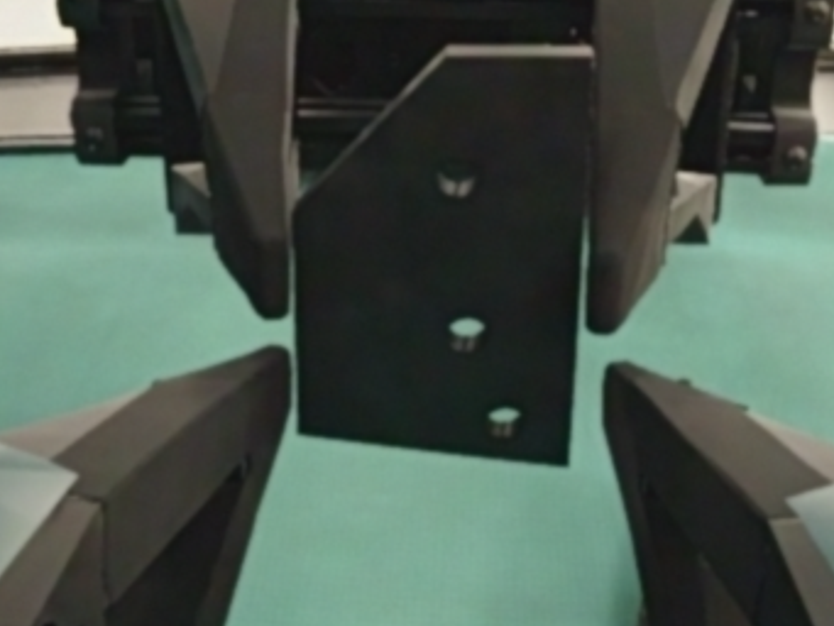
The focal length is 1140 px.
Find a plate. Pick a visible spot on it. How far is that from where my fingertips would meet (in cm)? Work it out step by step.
Where the fingertips would meet: at (447, 381), depth ≈ 16.6 cm
Plate: at (483, 238), depth ≈ 14.3 cm
Forward = object depth − fingertip depth = 14.3 − 16.6 = -2.3 cm
Right of the fingertips ≈ 0.4 cm
Down from the fingertips ≈ -2.1 cm
Straight-line distance = √(forward² + right² + down²) = √((-2.3)² + 0.4² + (-2.1)²) = 3.1 cm
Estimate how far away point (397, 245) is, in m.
0.14
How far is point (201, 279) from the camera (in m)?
0.50
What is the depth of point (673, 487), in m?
0.13
